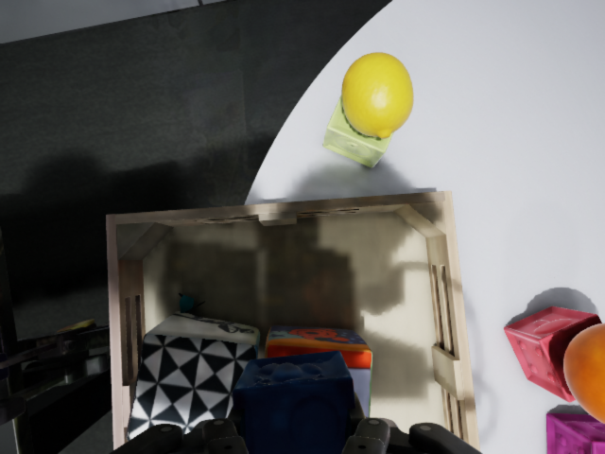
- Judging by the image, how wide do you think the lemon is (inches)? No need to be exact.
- approximately 2 in
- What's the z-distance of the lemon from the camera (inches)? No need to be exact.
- approximately 10 in
